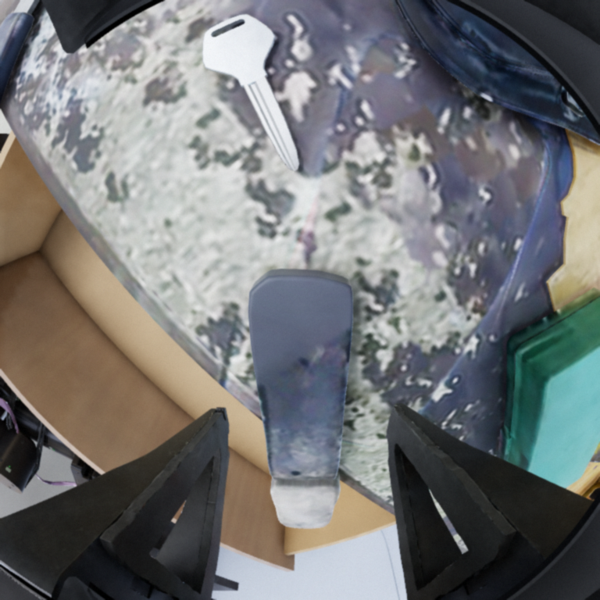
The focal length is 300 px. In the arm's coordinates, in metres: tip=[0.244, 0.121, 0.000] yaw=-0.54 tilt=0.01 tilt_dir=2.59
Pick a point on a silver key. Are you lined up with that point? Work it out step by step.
Silver key: at (223, 53)
Going straight down, the gripper lands at: (307, 389)
Error right in the image ≈ -0.025 m
Error up in the image ≈ 0.121 m
Image right, in the arm's axes = (cos(yaw), sin(yaw)) = (cos(-0.54), sin(-0.54)) = (0.858, -0.514)
Image up, in the arm's axes = (-sin(yaw), cos(yaw)) = (0.514, 0.858)
Move = error right × image right + error up × image up = -0.025 × (0.858, -0.514) + 0.121 × (0.514, 0.858) = (0.041, 0.117) m
New position = tip + move = (0.244, 0.121) + (0.041, 0.117) = (0.285, 0.238) m
Length of the move = √(0.041² + 0.117²) = 0.124 m
Lined up (within 0.02 m)? 0.124 ≥ 0.02, so no
